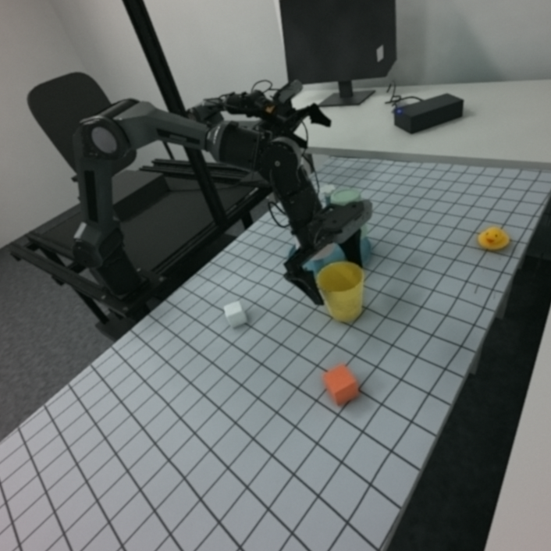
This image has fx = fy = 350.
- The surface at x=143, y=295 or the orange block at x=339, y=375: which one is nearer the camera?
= orange block at x=339, y=375
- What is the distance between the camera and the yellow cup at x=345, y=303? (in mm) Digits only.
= 563
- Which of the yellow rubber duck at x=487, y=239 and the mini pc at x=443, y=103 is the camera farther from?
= mini pc
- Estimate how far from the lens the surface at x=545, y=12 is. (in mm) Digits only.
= 1108
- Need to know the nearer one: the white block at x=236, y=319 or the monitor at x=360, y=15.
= white block
